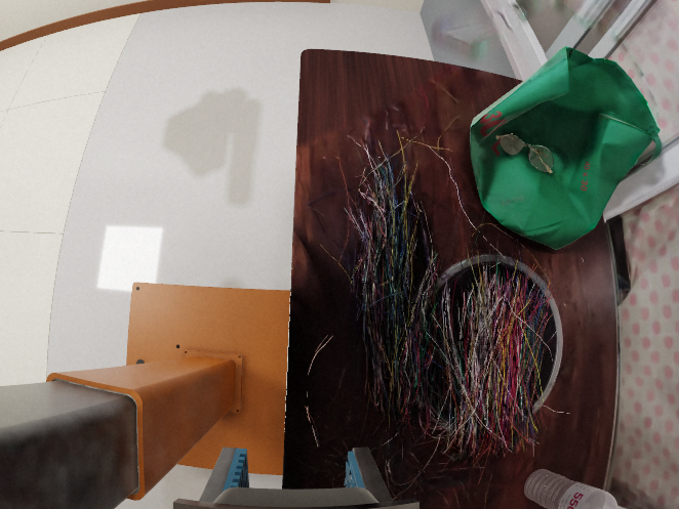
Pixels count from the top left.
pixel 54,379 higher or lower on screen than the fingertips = higher
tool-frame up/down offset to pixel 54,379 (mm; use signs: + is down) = 71
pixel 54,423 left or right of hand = left
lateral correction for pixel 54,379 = left
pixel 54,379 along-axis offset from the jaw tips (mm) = 224
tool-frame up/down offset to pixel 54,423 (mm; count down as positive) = 45
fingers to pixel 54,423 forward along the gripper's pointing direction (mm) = 83
